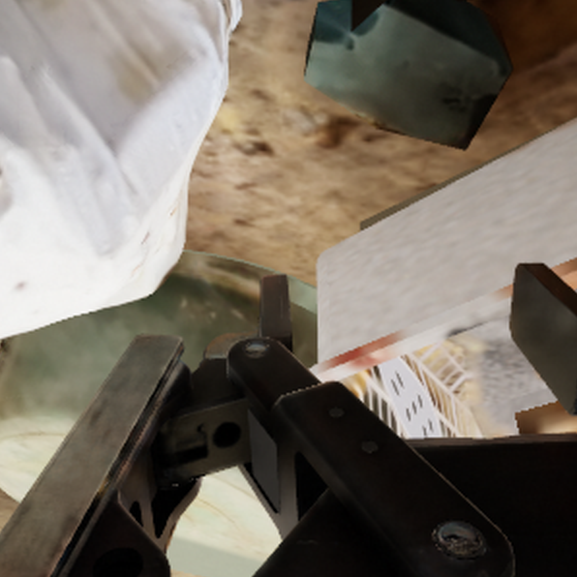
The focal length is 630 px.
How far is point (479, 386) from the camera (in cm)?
66.3
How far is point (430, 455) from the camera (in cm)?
9.3
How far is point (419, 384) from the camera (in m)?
0.602
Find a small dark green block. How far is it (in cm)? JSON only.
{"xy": [388, 76], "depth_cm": 43.9}
